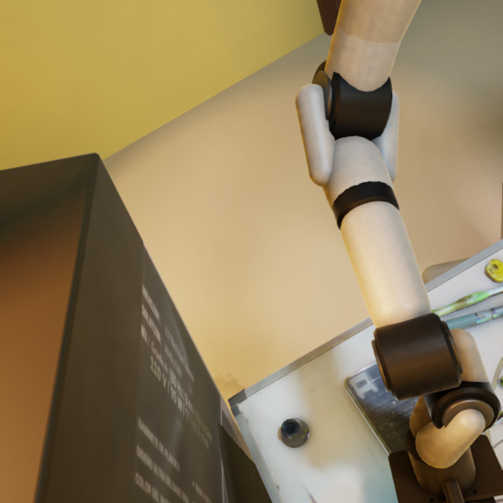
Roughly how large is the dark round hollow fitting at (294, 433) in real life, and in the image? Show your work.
Physical span ~ 3.8 cm
Edges: (294, 417), (294, 447)
Span in pixels = 447 - 417 = 30 px
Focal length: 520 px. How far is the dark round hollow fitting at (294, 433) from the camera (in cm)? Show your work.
Distance from the camera = focal length * physical span / span in pixels = 520 * 3.8 / 30 = 65.9 cm
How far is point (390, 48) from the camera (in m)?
0.507
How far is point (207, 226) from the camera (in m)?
2.087
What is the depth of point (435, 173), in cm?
185.7
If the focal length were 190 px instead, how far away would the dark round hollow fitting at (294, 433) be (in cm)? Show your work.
Distance from the camera = focal length * physical span / span in pixels = 190 * 3.8 / 30 = 24.1 cm
